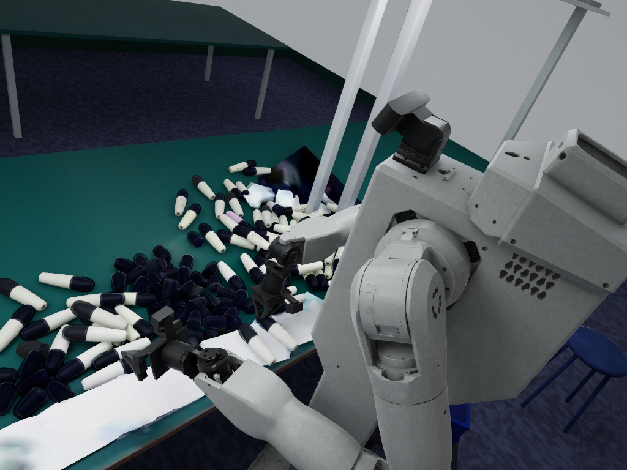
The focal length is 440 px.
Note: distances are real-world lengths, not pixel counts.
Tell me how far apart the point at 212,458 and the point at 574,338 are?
1.744 metres

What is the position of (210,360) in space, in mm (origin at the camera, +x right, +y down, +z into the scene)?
(-200, 243, 856)

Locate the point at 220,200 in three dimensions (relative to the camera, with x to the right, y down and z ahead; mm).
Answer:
(-356, -133, 1695)

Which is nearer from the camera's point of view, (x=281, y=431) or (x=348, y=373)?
(x=281, y=431)

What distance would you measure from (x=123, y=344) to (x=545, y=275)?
0.945 metres

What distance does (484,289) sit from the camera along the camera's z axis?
0.708 metres

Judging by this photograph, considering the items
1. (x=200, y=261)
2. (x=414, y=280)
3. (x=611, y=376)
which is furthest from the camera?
(x=611, y=376)

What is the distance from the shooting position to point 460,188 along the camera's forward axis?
2.370 feet

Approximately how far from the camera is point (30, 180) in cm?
154.4

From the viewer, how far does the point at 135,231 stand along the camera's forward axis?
1.476m

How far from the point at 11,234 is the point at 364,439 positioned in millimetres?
1165

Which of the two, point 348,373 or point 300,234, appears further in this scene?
point 300,234

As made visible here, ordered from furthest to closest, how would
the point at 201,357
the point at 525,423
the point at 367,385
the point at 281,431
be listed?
the point at 525,423 > the point at 367,385 > the point at 201,357 > the point at 281,431

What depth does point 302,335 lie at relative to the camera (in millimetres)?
1290

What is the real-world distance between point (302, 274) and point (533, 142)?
35.76 inches

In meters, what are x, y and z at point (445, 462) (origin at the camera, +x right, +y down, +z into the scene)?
(0.203, 0.350, 0.679)

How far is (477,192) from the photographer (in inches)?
25.90

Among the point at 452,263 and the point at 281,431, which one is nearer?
the point at 452,263

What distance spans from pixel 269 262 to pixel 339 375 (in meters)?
0.369

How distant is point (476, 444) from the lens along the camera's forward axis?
6.768ft

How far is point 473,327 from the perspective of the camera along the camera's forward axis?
0.745 metres

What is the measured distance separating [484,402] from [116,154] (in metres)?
2.125

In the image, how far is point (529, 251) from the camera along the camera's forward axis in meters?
0.605
